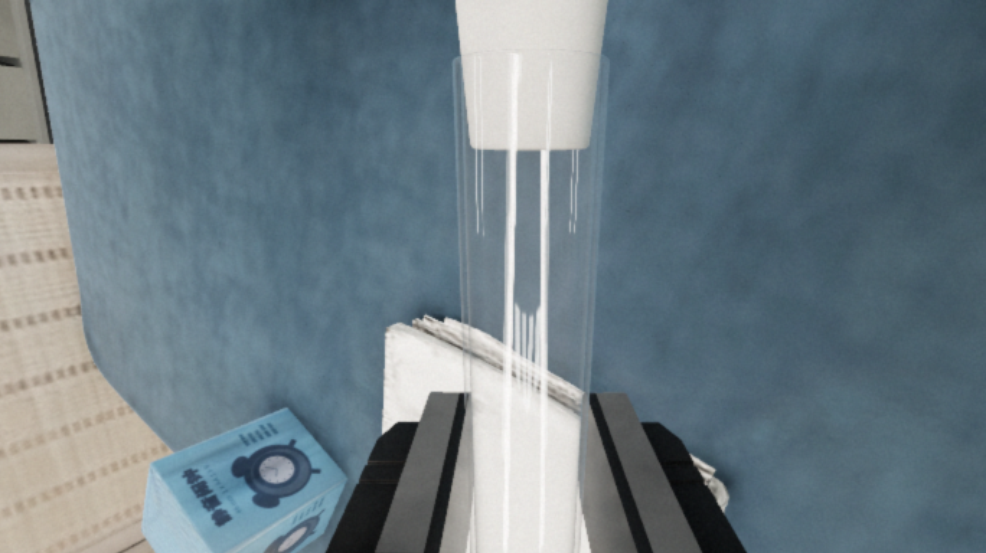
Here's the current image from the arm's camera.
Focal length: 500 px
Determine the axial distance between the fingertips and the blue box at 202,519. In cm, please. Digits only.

14.3

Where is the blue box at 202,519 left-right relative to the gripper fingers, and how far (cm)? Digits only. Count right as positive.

-16.6

